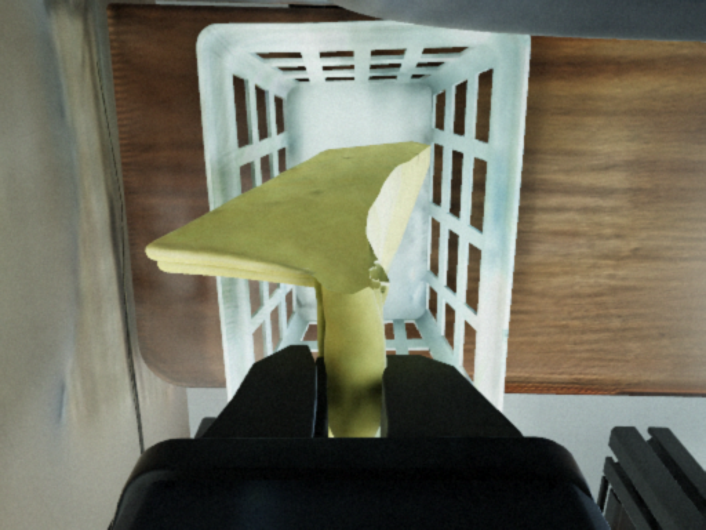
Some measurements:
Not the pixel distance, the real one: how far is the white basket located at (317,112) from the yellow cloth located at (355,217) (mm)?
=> 133
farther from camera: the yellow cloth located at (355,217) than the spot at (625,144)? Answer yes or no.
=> No
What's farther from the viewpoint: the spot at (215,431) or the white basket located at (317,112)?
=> white basket located at (317,112)
